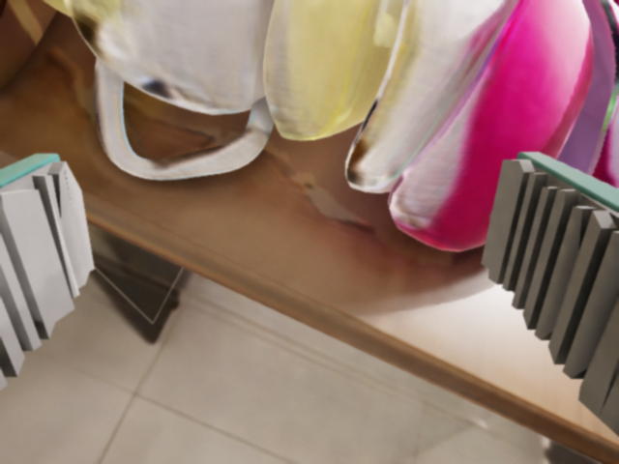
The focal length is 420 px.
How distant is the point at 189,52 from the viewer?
146 millimetres

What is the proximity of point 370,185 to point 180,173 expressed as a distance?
80 millimetres

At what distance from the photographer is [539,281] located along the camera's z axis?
0.07 metres

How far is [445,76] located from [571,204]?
0.314ft

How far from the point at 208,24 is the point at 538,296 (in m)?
0.13

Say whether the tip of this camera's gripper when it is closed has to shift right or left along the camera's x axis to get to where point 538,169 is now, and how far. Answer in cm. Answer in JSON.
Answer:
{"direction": "right", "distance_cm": 4.2}

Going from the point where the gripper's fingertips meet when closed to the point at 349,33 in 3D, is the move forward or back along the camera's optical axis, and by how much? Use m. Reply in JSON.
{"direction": "forward", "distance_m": 0.063}

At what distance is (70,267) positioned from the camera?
7.3 centimetres

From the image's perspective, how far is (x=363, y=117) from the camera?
179mm

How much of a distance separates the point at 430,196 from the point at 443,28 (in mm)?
61

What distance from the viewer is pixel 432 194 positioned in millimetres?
165

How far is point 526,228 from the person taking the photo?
71 millimetres

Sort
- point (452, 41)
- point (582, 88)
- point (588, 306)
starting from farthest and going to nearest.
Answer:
1. point (582, 88)
2. point (452, 41)
3. point (588, 306)

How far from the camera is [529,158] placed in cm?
7.6

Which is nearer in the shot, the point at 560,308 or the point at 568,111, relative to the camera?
the point at 560,308

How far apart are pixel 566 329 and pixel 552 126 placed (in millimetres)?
117

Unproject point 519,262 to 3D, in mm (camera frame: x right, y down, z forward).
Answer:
(37, 5, 74)

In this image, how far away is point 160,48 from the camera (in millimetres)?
144

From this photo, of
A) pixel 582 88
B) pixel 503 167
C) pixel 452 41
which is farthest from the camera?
pixel 582 88

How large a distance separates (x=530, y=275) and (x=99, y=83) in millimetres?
166

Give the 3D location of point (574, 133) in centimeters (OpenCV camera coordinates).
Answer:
(16.8, -6.2, 26.3)

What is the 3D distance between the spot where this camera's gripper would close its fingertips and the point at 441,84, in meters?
0.09

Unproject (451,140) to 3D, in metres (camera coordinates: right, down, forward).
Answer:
(0.050, -0.032, 0.147)

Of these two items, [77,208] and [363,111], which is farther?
[363,111]

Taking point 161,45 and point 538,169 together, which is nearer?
point 538,169

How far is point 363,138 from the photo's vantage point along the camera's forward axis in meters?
0.16

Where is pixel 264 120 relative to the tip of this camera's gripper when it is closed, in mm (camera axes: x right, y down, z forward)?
(-16, -44, 94)
